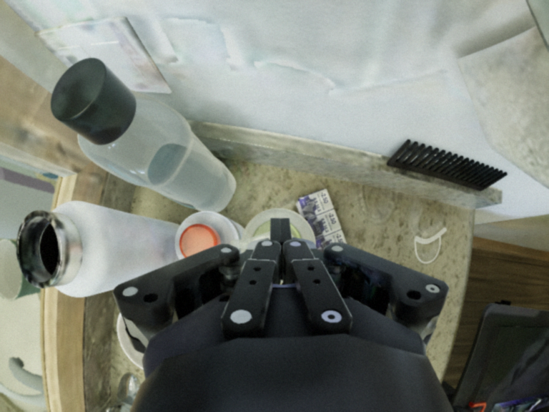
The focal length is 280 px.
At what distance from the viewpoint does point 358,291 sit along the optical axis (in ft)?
0.39

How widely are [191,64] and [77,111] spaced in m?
0.11

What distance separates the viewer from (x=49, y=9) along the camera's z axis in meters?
0.12

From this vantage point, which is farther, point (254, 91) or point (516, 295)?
point (516, 295)

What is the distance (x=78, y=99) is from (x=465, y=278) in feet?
1.71

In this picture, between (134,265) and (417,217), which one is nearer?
(134,265)

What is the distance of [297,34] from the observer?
6.00 inches

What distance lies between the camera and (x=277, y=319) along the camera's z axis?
0.264 feet

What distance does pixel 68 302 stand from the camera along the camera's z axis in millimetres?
253

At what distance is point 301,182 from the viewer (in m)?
0.39

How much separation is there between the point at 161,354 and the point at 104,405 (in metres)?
0.46

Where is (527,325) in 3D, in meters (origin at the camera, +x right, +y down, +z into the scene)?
(0.506, 0.240, 0.357)

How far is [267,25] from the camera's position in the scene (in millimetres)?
148

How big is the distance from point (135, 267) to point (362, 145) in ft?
0.88

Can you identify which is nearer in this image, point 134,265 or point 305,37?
point 305,37

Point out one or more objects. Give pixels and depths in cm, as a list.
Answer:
- dental floss pick (444, 229): 37.4 cm
- black comb (477, 176): 28.2 cm

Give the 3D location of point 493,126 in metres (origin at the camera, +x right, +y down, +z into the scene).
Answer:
(0.132, -0.048, 0.127)

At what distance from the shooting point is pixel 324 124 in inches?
10.93
